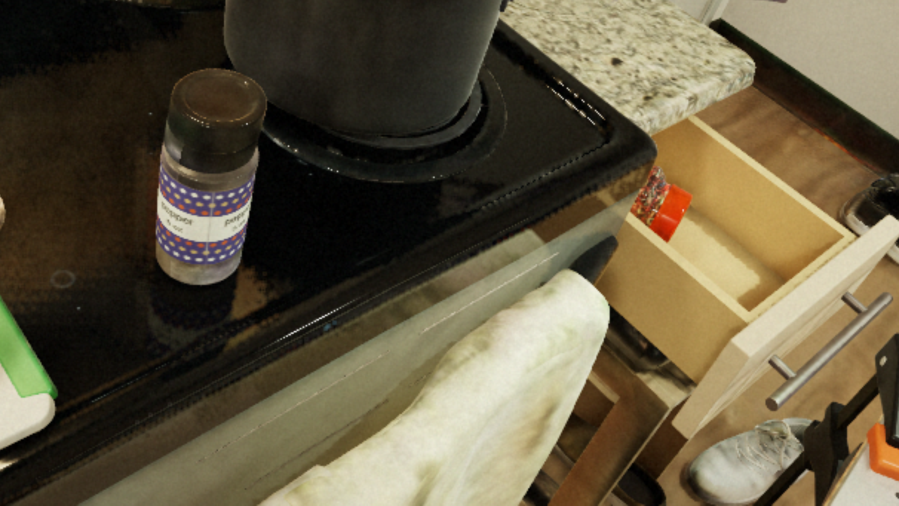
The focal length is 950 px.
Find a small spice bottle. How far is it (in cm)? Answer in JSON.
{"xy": [193, 239], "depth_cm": 46.6}
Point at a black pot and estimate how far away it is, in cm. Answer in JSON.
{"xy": [290, 0], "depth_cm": 53.7}
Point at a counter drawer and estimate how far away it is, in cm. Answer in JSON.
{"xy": [754, 284], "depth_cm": 85.2}
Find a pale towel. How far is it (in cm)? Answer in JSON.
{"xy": [530, 352], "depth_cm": 58.5}
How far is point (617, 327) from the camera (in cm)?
111.9
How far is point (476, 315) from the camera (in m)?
0.612
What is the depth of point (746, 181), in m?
0.862
